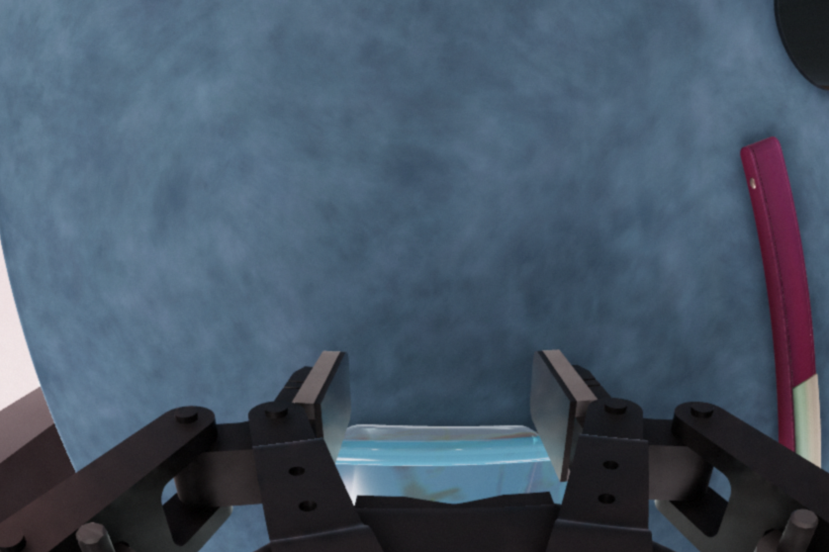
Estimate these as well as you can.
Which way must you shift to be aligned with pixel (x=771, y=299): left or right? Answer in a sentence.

That's right.

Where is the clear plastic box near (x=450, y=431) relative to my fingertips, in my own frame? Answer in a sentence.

The clear plastic box near (x=450, y=431) is 0.3 inches to the right, 2.1 inches down and 2.6 inches forward.

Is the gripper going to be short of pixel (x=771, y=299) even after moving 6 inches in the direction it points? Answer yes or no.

No

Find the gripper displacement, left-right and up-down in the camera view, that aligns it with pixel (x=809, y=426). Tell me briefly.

Approximately 8.4 inches to the right and 2.9 inches down.

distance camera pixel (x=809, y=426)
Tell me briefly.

Around 8.2 inches.

